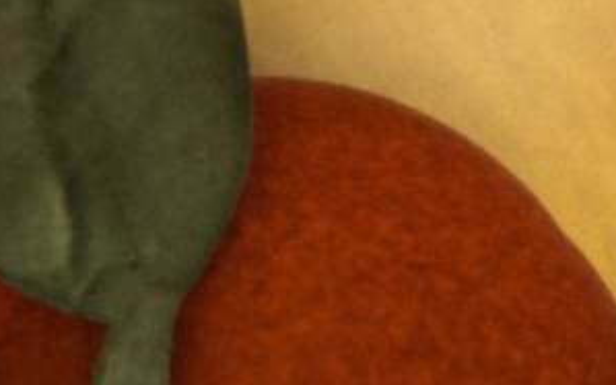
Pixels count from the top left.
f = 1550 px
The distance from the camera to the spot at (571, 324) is 5.8 inches.
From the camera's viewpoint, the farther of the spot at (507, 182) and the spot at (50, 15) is the spot at (507, 182).
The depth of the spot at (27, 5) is 4.7 inches.
